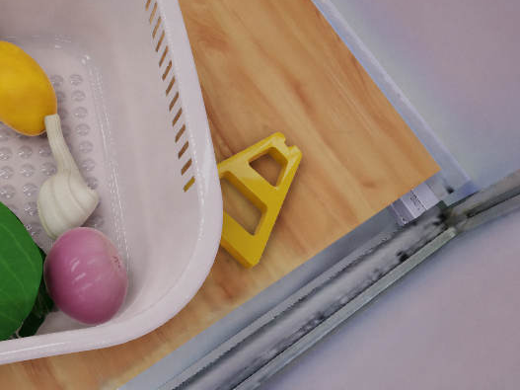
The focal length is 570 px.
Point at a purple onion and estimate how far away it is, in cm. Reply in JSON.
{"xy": [96, 280], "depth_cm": 41.3}
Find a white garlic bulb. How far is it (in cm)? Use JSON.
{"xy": [56, 208], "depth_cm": 46.2}
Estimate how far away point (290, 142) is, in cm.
58.4
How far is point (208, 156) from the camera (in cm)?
38.5
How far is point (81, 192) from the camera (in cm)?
46.7
